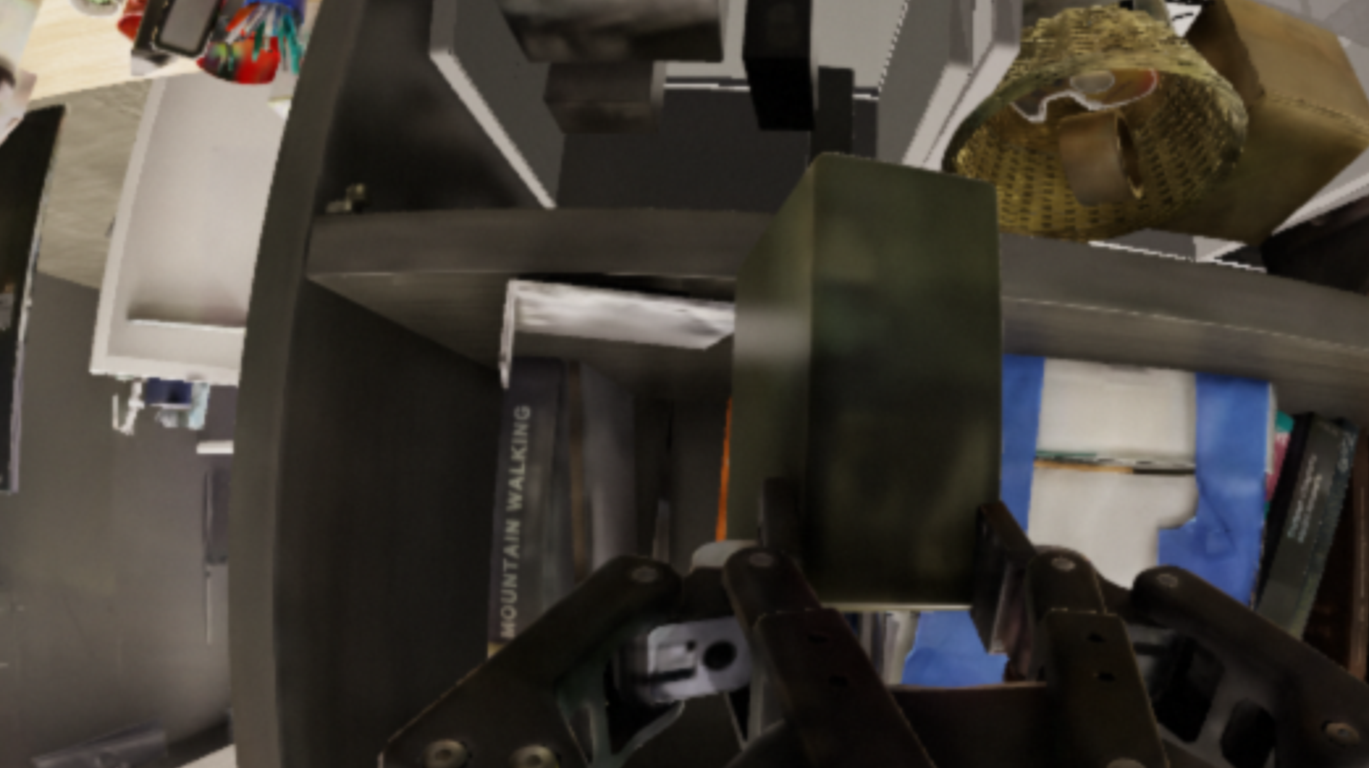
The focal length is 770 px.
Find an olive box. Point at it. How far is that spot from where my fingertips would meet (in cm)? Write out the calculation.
Where the fingertips would meet: pixel (872, 518), depth ≈ 17.0 cm
Olive box: pixel (885, 423), depth ≈ 14.8 cm
Ahead = object depth − fingertip depth = 14.8 − 17.0 = -2.2 cm
Right of the fingertips ≈ -0.1 cm
Down from the fingertips ≈ -2.0 cm
Straight-line distance = √(ahead² + right² + down²) = √((-2.2)² + (-0.1)² + (-2.0)²) = 3.0 cm
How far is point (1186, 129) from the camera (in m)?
0.395
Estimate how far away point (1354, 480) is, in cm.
45.6
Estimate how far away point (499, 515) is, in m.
0.439
